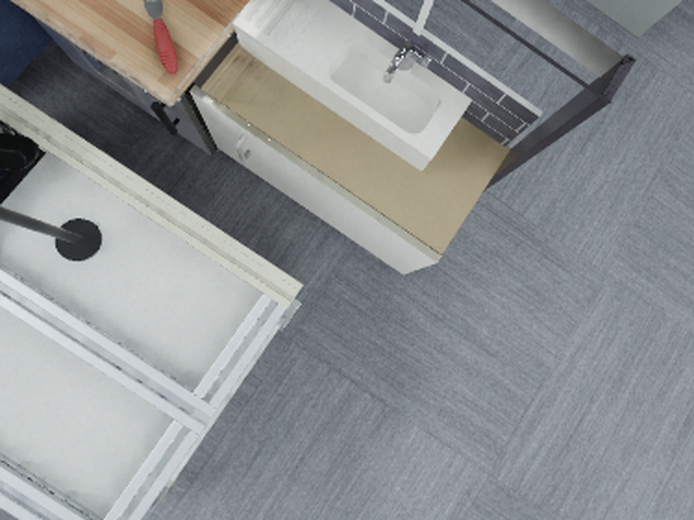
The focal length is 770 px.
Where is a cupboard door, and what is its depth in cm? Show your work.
Pixel: (328, 208)
Edge pixels: (200, 112), (423, 267)
Apparent size = sqrt((423 - 200)^2 + (267 - 112)^2) = 272 px
Physical size: about 47.1 cm
Distance = focal length * physical size / apparent size = 770 * 47.1 / 272 = 133.3 cm
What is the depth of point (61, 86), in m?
1.591
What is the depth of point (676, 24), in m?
1.899
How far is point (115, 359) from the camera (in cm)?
103.7
